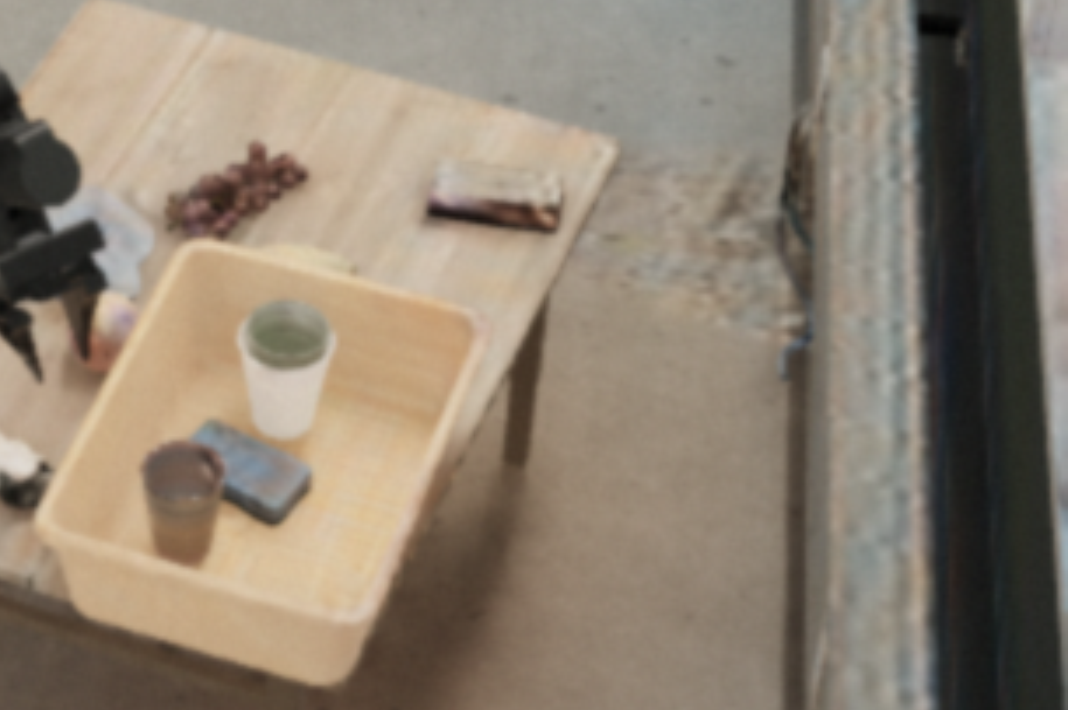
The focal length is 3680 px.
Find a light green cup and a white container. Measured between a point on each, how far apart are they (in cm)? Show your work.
Light green cup: pixel (267, 334), depth ≈ 336.2 cm
White container: pixel (292, 393), depth ≈ 331.8 cm
Difference in the image plane ≈ 5.5 cm
Depth difference = 336.2 - 331.8 = 4.4 cm
Straight-line distance = √(difference in the image plane² + depth difference²) = √(5.5² + 4.4²) = 7.0 cm
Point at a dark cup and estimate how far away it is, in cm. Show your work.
Location: (190, 484)
Edge pixels: (147, 503), (219, 503)
Size in pixels = 219 - 147 = 72 px
Physical size ≈ 6.2 cm
Depth = focal length · physical size / size in pixels = 3680 · 6.2 / 72 = 316.9 cm
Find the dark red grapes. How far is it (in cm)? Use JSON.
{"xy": [183, 211], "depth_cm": 357.2}
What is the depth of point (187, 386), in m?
3.412
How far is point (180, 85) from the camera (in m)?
3.772
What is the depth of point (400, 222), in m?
3.613
